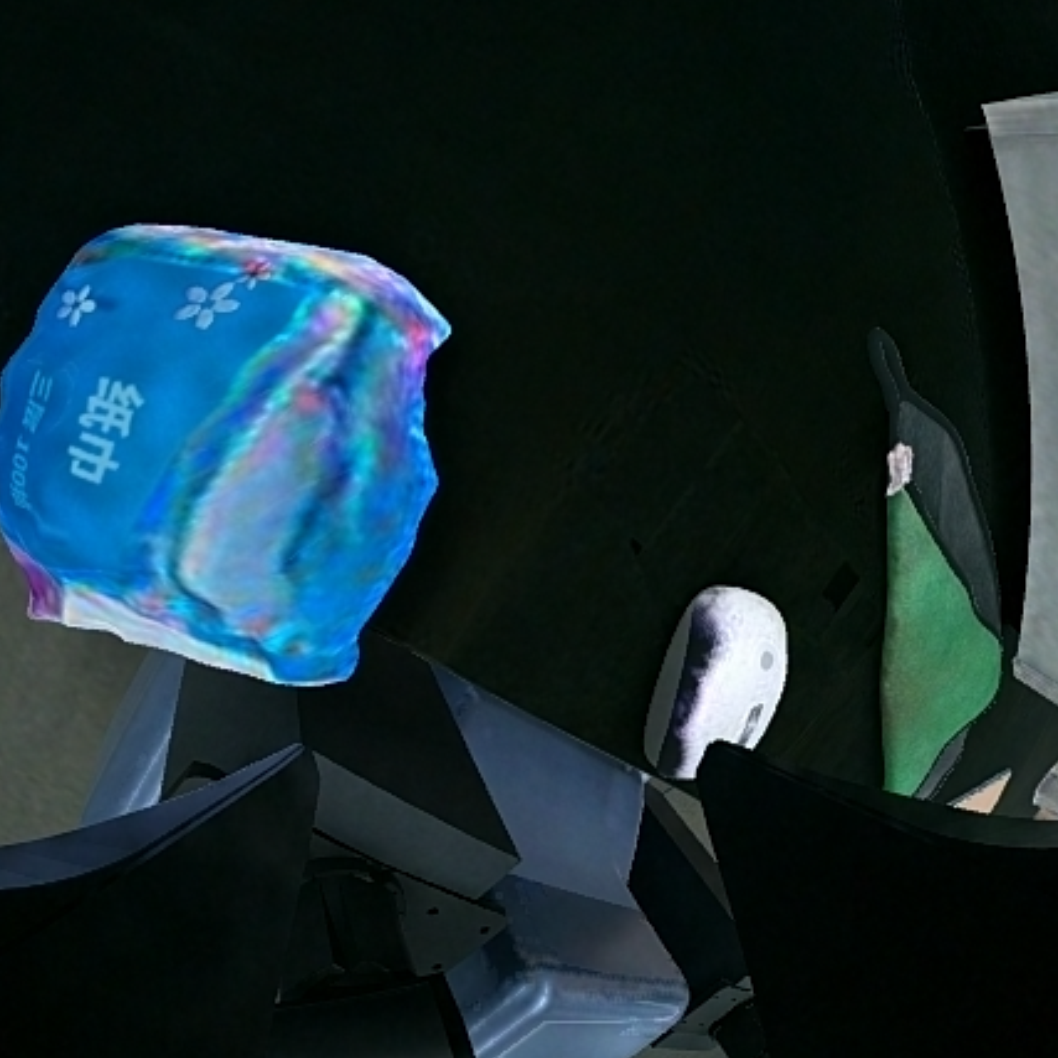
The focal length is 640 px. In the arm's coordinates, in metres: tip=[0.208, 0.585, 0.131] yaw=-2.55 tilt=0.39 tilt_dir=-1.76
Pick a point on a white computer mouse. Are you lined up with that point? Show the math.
White computer mouse: at (732, 662)
Where the gripper would land: (395, 544)
Offset right in the picture ≈ 0.133 m
Offset up in the picture ≈ -0.055 m
Picture right, in the arm's axes = (cos(yaw), sin(yaw)) = (cos(-2.55), sin(-2.55)) = (-0.830, -0.558)
Picture up, in the arm's axes = (-sin(yaw), cos(yaw)) = (0.558, -0.830)
Move = offset right × picture right + offset up × picture up = 0.133 × (-0.830, -0.558) + (-0.055) × (0.558, -0.830) = (-0.141, -0.029) m
New position = tip + move = (0.208, 0.585) + (-0.141, -0.029) = (0.067, 0.556) m
Length of the move = √((-0.141)² + (-0.029)²) = 0.144 m
Lined up (within 0.02 m)? 0.144 ≥ 0.02, so no
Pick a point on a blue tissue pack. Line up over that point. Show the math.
Blue tissue pack: at (184, 496)
Where the gripper would land: (395, 544)
Offset right in the picture ≈ -0.063 m
Offset up in the picture ≈ 0.036 m
Picture right, in the arm's axes = (cos(yaw), sin(yaw)) = (cos(-2.55), sin(-2.55)) = (-0.830, -0.558)
Picture up, in the arm's axes = (-sin(yaw), cos(yaw)) = (0.558, -0.830)
Move = offset right × picture right + offset up × picture up = -0.063 × (-0.830, -0.558) + 0.036 × (0.558, -0.830) = (0.072, 0.005) m
New position = tip + move = (0.208, 0.585) + (0.072, 0.005) = (0.280, 0.590) m
Length of the move = √(0.072² + 0.005²) = 0.072 m
Lined up to begin with (within 0.02 m)? 0.072 ≥ 0.02, so no
